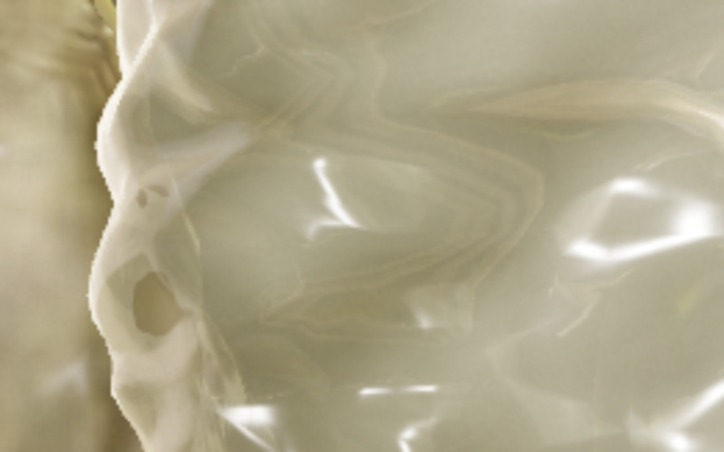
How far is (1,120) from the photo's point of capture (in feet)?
0.514

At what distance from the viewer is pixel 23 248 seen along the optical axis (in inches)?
6.31

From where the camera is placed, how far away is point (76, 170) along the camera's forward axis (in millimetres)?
163

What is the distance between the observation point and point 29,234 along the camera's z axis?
0.161m
